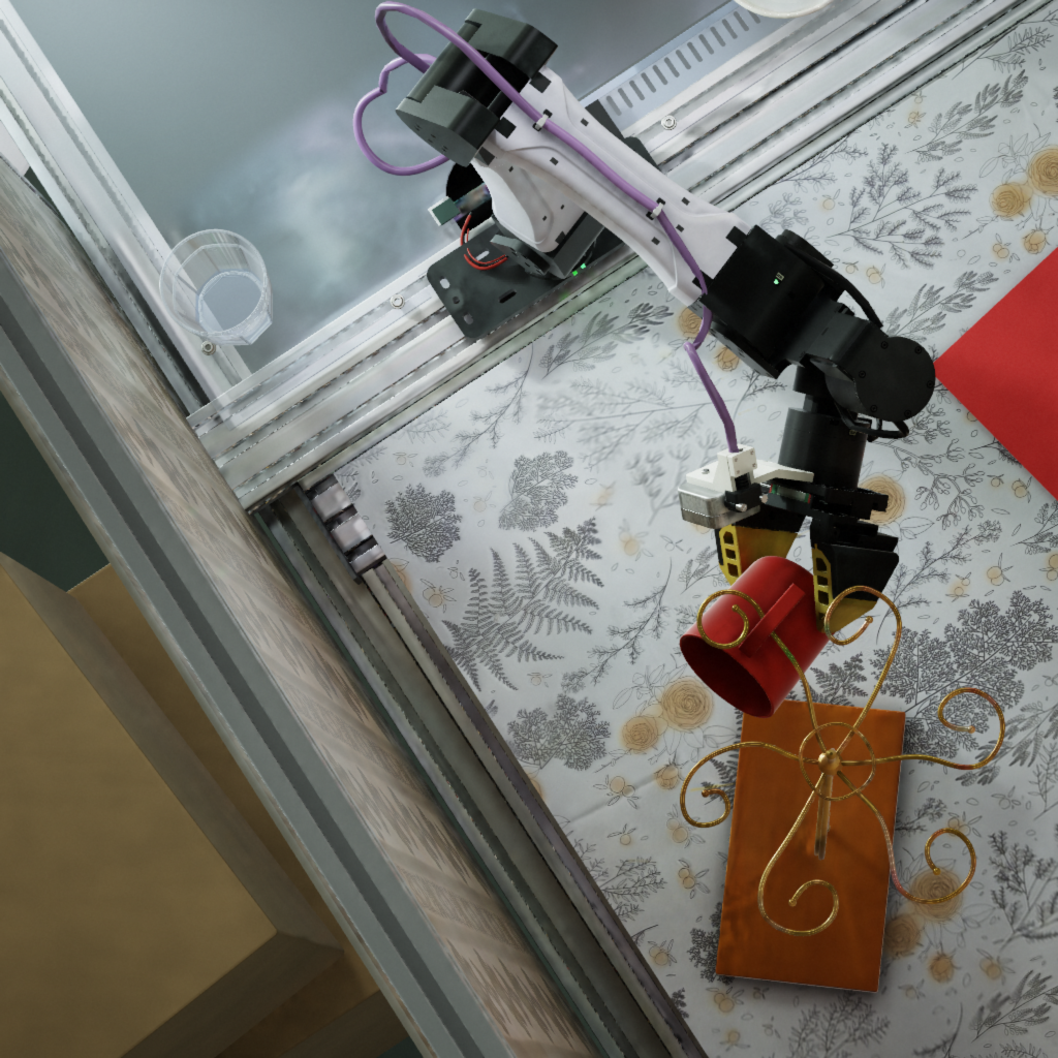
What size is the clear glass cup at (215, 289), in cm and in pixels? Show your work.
Actual span ≈ 8.9 cm
Edges: (215, 229), (215, 344)
Span in pixels = 344 - 229 = 115 px
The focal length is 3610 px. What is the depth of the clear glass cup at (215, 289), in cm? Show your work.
Depth = focal length × actual span / span in pixels = 3610 × 8.9 / 115 = 279.4 cm
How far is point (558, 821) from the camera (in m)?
2.78
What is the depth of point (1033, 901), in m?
2.73
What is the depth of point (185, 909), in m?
2.81
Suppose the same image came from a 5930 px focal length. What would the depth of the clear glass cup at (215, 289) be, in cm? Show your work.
Depth = focal length × actual span / span in pixels = 5930 × 8.9 / 115 = 458.9 cm
